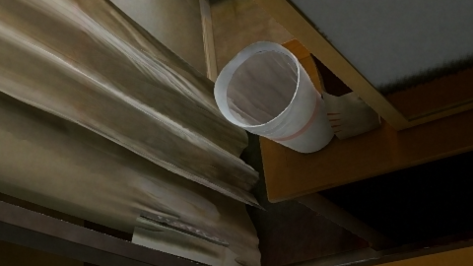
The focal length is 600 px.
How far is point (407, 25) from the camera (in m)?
1.136
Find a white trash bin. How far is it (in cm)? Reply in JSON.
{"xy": [287, 98], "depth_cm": 177.2}
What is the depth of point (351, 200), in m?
1.835
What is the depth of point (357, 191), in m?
1.769
